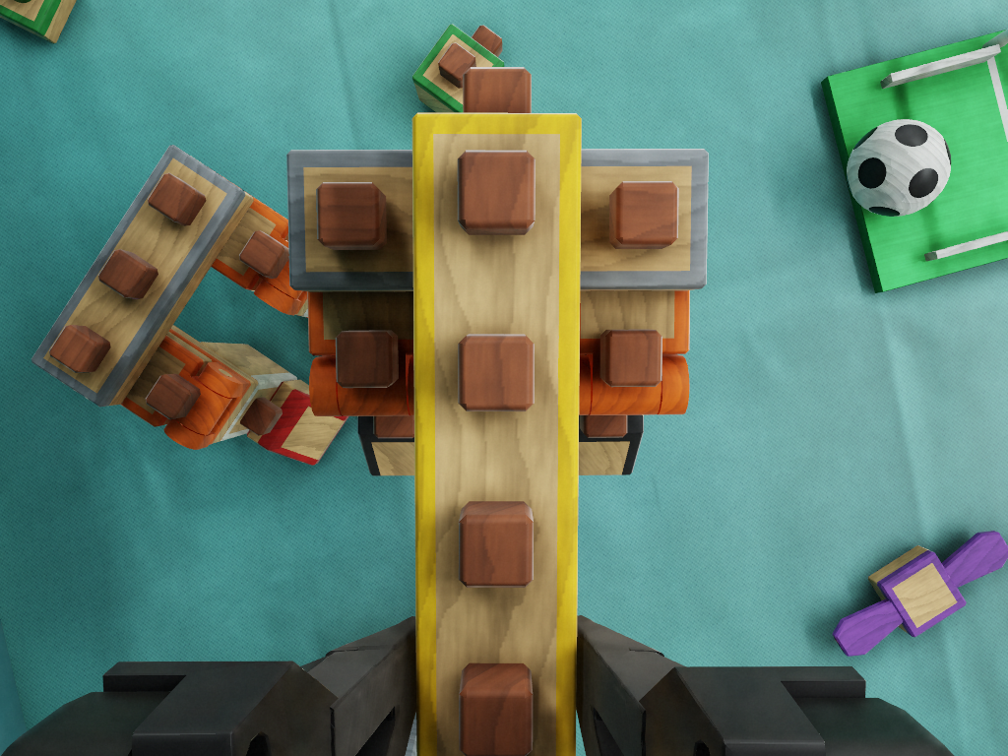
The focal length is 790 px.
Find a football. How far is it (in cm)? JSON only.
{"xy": [898, 169], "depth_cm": 35.0}
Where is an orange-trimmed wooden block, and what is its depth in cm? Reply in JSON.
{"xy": [203, 387], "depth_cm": 30.5}
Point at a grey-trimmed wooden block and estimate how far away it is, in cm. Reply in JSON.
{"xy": [137, 322], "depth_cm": 28.9}
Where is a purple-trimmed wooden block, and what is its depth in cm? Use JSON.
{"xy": [930, 585], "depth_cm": 38.8}
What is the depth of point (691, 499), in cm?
40.3
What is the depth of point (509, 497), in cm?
15.1
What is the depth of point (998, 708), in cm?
40.6
